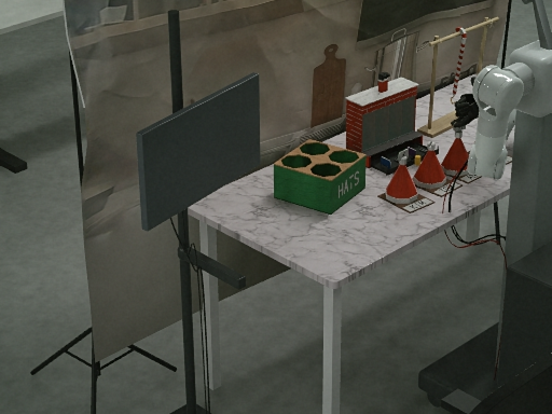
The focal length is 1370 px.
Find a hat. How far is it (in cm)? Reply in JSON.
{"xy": [402, 189], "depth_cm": 452.6}
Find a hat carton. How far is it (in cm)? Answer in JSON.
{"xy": [325, 178], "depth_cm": 443.0}
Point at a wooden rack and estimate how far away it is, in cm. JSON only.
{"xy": [438, 128], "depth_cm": 502.2}
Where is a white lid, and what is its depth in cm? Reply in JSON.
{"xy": [377, 95], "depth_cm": 475.9}
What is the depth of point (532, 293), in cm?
431.7
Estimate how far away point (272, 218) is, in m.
4.464
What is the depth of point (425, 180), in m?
4.625
